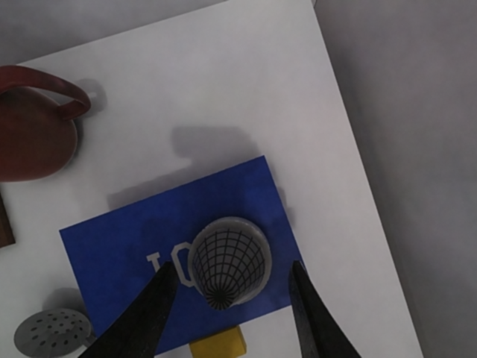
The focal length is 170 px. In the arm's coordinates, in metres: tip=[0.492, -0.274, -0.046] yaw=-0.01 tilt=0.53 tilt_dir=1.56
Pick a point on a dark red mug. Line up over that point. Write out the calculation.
Dark red mug: at (27, 119)
Spot straight below the gripper: (236, 255)
Offset right in the image: about -0.170 m
Offset up in the image: about 0.106 m
Image right, in the arm's axes = (cos(yaw), sin(yaw)) = (cos(-0.01), sin(-0.01)) = (1.000, -0.010)
Image up, in the arm's axes = (-sin(yaw), cos(yaw)) = (0.010, 1.000)
Move = offset right * image right + offset up * image up = -0.170 * (1.000, -0.010) + 0.106 * (0.010, 1.000) = (-0.169, 0.108) m
Target = tip + move = (0.492, -0.274) + (-0.169, 0.108) = (0.323, -0.166) m
Distance to move = sqrt((-0.169)^2 + 0.108^2) = 0.201 m
Already lined up (within 0.02 m)? 0.201 >= 0.02, so no
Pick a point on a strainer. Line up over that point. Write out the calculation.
Strainer: at (74, 327)
Spot straight below the gripper: (236, 255)
Offset right in the image: about -0.176 m
Offset up in the image: about -0.098 m
Image right, in the arm's axes = (cos(yaw), sin(yaw)) = (cos(-0.01), sin(-0.01)) = (1.000, -0.010)
Image up, in the arm's axes = (-sin(yaw), cos(yaw)) = (0.010, 1.000)
Move = offset right * image right + offset up * image up = -0.176 * (1.000, -0.010) + (-0.098) * (0.010, 1.000) = (-0.177, -0.096) m
Target = tip + move = (0.492, -0.274) + (-0.177, -0.096) = (0.315, -0.370) m
Distance to move = sqrt((-0.177)^2 + (-0.096)^2) = 0.201 m
Already lined up (within 0.02 m)? 0.201 >= 0.02, so no
